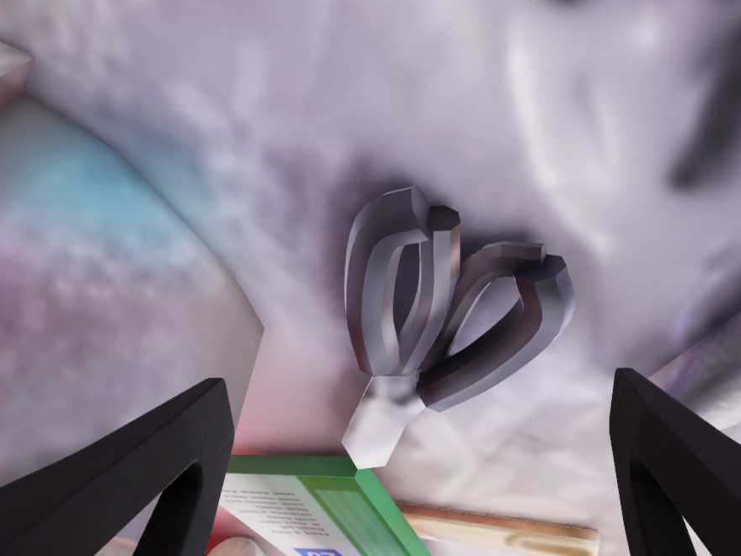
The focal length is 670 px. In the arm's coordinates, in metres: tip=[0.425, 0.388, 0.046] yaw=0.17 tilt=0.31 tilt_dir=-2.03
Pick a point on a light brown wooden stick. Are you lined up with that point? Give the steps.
Light brown wooden stick: at (478, 531)
Spot straight below the gripper: (474, 206)
Gap right in the image: about 0.003 m
Gap up in the image: about -0.161 m
Image right, in the arm's axes = (cos(yaw), sin(yaw)) = (cos(0.17), sin(0.17)) = (0.986, 0.169)
Image up, in the arm's axes = (-sin(yaw), cos(yaw)) = (-0.169, 0.986)
Move = gap right * image right + gap up * image up = 0.003 * (0.986, 0.169) + (-0.161) * (-0.169, 0.986) = (0.030, -0.158) m
Goal = tip + move = (0.425, 0.388) + (0.030, -0.158) = (0.455, 0.230) m
Length of the move = sqrt(0.030^2 + (-0.158)^2) = 0.161 m
Lined up (within 0.02 m)? 0.161 >= 0.02, so no
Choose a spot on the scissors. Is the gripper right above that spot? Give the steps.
Scissors: at (398, 387)
Spot straight below the gripper: (474, 206)
Gap right in the image: about -0.021 m
Gap up in the image: about -0.063 m
Image right, in the arm's axes = (cos(yaw), sin(yaw)) = (cos(0.17), sin(0.17)) = (0.986, 0.169)
Image up, in the arm's axes = (-sin(yaw), cos(yaw)) = (-0.169, 0.986)
Move = gap right * image right + gap up * image up = -0.021 * (0.986, 0.169) + (-0.063) * (-0.169, 0.986) = (-0.010, -0.066) m
Goal = tip + move = (0.425, 0.388) + (-0.010, -0.066) = (0.415, 0.322) m
Length of the move = sqrt((-0.010)^2 + (-0.066)^2) = 0.067 m
Lined up (within 0.02 m)? 0.067 >= 0.02, so no
